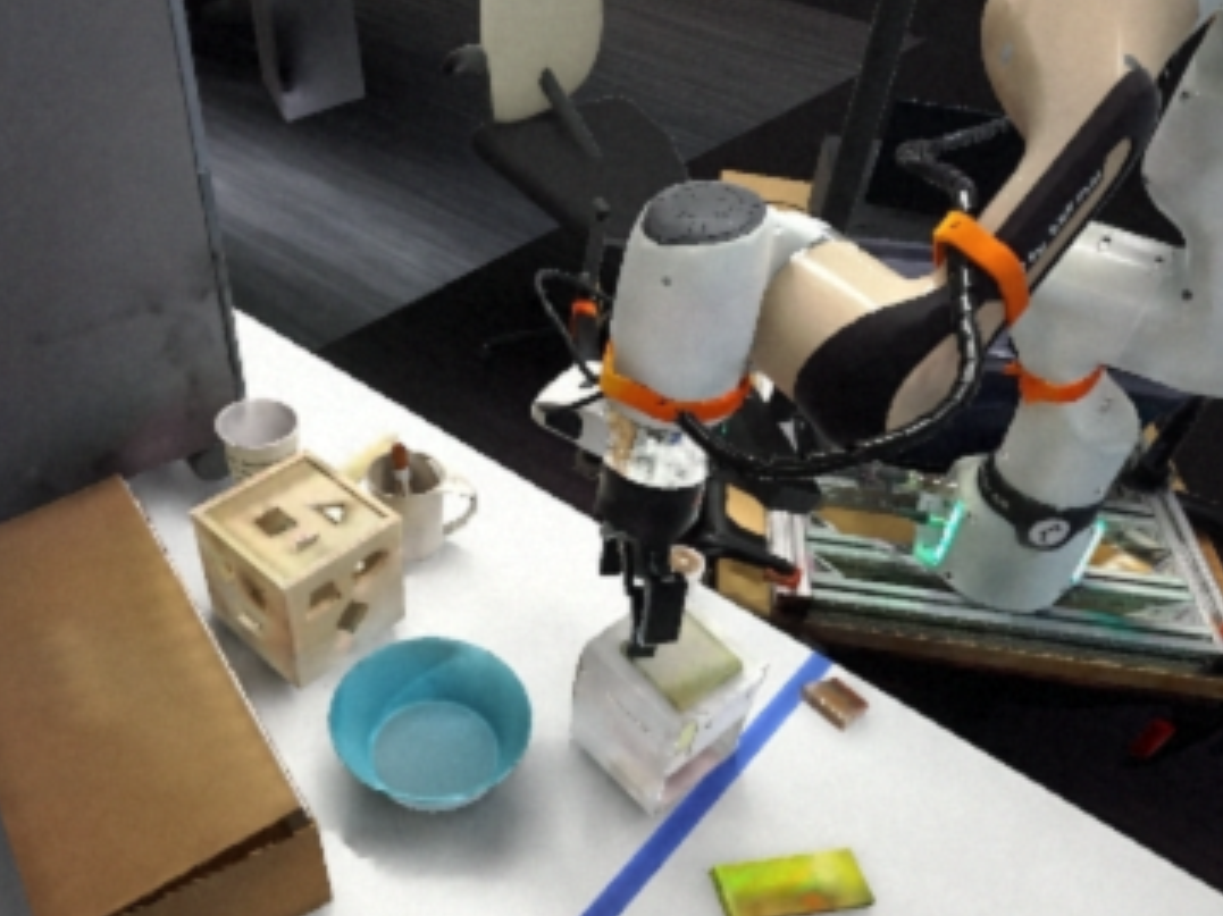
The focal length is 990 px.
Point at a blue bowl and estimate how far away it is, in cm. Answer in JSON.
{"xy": [447, 709], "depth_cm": 96.6}
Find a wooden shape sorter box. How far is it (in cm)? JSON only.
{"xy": [274, 624], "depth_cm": 93.3}
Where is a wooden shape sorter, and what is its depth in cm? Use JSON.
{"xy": [308, 495], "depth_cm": 97.1}
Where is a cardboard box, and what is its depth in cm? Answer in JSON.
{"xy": [131, 818], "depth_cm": 71.6}
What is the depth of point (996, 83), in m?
0.614
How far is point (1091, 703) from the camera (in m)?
1.171
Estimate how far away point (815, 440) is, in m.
1.284
